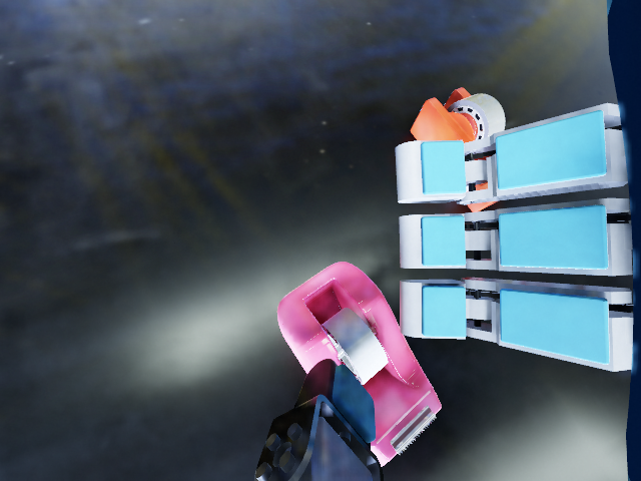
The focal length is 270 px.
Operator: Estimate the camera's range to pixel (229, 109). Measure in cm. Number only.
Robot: 23.0
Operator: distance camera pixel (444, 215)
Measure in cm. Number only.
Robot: 12.1
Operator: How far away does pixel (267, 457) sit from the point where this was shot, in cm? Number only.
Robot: 7.6
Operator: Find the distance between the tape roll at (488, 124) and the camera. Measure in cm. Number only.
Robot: 18.7
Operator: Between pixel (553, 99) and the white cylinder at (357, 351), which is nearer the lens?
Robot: white cylinder at (357, 351)
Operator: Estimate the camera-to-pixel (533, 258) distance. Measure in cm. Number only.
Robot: 10.5
